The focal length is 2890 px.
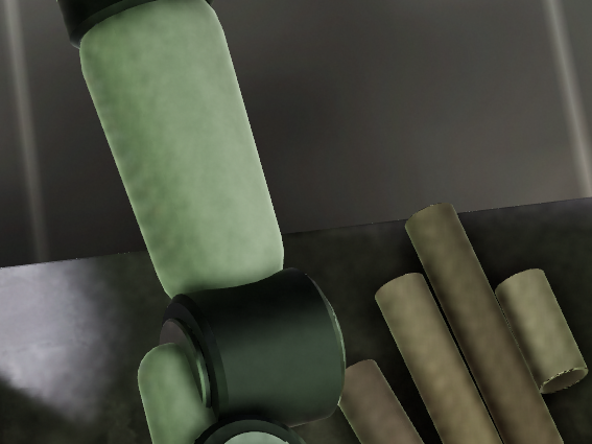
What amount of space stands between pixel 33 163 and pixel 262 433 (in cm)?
115.5

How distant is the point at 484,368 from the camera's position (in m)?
1.391

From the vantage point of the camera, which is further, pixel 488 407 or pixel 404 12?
pixel 404 12

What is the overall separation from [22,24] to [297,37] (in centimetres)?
22.1

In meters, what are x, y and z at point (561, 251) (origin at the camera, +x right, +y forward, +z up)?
(0.132, 1.439, -0.015)

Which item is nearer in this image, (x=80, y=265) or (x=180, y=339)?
(x=180, y=339)

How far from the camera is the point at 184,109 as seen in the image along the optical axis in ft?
3.868

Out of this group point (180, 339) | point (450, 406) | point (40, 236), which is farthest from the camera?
point (40, 236)

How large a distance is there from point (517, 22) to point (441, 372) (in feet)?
3.137

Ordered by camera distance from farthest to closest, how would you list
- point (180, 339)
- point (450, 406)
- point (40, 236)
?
point (40, 236) > point (450, 406) > point (180, 339)

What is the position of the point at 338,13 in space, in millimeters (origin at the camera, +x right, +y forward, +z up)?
(34, 2318, 167)

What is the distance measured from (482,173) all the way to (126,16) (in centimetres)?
109.2

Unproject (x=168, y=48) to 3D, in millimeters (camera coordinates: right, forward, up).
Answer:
(-52, 1184, 71)

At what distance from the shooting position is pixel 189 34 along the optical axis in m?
1.189

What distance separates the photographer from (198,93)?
1182mm

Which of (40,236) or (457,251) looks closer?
(457,251)

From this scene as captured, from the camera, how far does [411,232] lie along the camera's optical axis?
1426 millimetres

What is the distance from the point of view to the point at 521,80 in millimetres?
2289

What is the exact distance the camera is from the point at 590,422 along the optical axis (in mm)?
1403

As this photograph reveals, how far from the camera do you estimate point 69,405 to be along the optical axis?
141.6 centimetres

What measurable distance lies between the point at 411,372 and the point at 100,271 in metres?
0.167

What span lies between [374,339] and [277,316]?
270 millimetres

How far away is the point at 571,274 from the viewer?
143.4 cm
